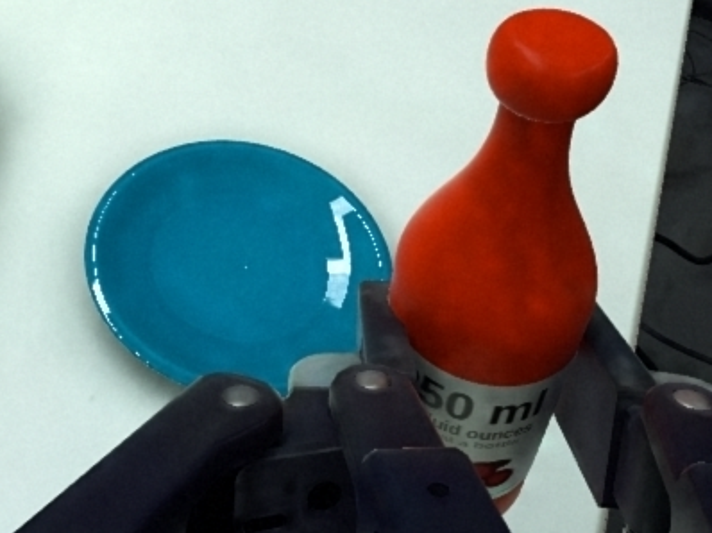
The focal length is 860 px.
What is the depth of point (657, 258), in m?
1.383
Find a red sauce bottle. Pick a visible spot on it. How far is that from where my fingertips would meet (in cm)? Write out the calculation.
Where the fingertips would meet: at (466, 330), depth ~ 16.6 cm
Red sauce bottle: at (482, 283), depth ~ 13.0 cm
Forward = object depth - fingertip depth = 13.0 - 16.6 = -3.6 cm
Right of the fingertips ~ -0.6 cm
Down from the fingertips ~ -1.5 cm
Straight-line distance = sqrt(forward**2 + right**2 + down**2) = sqrt((-3.6)**2 + (-0.6)**2 + (-1.5)**2) = 3.9 cm
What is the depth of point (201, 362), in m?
0.249
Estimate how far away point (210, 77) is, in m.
0.356
